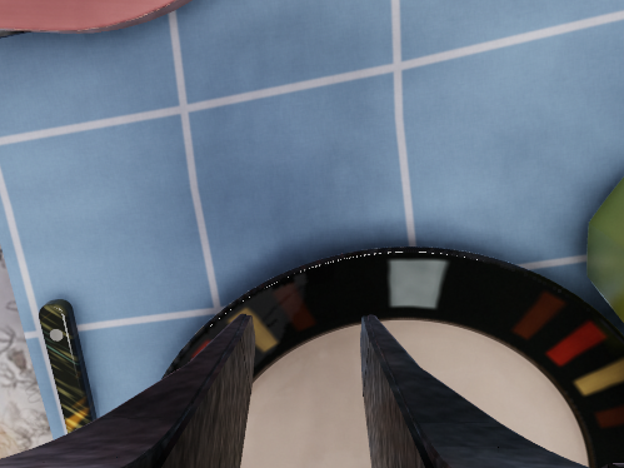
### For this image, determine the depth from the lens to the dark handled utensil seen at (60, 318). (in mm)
Roughly 245 mm.

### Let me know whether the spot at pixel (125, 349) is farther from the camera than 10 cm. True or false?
True.

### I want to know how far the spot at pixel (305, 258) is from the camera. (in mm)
Close to 245 mm.

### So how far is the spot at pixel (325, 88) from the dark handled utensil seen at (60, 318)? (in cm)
Close to 14.0 cm.

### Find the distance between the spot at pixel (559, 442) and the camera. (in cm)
Roughly 25.7 cm from the viewpoint.

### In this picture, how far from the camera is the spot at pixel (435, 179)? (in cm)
Maybe 23.6 cm.

